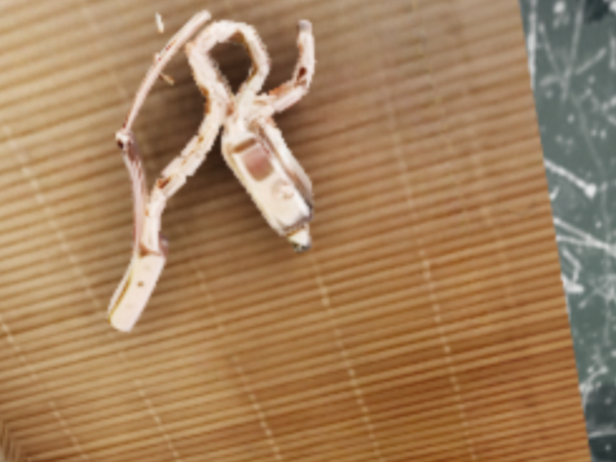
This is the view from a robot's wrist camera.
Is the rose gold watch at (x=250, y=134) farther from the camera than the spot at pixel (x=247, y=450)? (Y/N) N
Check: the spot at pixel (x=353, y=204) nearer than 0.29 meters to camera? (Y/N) Y
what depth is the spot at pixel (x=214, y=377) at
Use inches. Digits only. 6.0
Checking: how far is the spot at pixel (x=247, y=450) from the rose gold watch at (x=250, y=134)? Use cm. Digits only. 9.3
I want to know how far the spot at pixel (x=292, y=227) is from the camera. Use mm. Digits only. 114
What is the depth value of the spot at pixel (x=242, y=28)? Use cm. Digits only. 10.9
